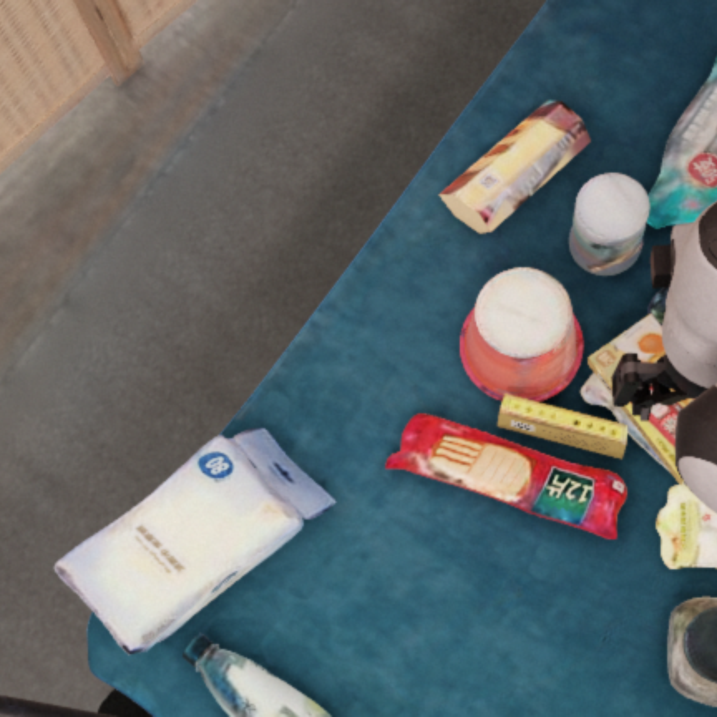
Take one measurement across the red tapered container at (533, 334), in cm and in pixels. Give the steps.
Real size ≈ 11.8 cm
Endpoints: (461, 334), (582, 334)
Apparent size = 582 - 461 = 121 px
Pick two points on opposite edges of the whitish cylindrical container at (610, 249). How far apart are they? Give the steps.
Real size ≈ 6.8 cm
Endpoints: (569, 244), (638, 254)
Apparent size = √((638 - 569)² + (254 - 244)²) = 70 px
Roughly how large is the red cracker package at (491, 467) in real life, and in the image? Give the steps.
Real size ≈ 21.7 cm
Endpoints: (401, 439), (620, 508)
Apparent size = √((620 - 401)² + (508 - 439)²) = 230 px
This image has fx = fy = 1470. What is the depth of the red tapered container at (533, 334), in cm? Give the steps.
Depth = focal length · real size / apparent size = 1470 · 11.8 / 121 = 143.4 cm
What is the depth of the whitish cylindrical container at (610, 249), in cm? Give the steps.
Depth = focal length · real size / apparent size = 1470 · 6.8 / 70 = 142.8 cm
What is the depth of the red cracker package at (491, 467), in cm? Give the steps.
Depth = focal length · real size / apparent size = 1470 · 21.7 / 230 = 138.7 cm
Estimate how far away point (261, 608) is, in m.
1.456
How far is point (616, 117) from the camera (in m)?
1.533
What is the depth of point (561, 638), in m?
1.396
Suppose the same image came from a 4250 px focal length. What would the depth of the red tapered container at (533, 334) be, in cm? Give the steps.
Depth = focal length · real size / apparent size = 4250 · 11.8 / 121 = 414.5 cm
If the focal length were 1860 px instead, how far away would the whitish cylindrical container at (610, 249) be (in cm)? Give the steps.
Depth = focal length · real size / apparent size = 1860 · 6.8 / 70 = 180.7 cm
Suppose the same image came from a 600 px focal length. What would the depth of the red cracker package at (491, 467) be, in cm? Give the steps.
Depth = focal length · real size / apparent size = 600 · 21.7 / 230 = 56.6 cm
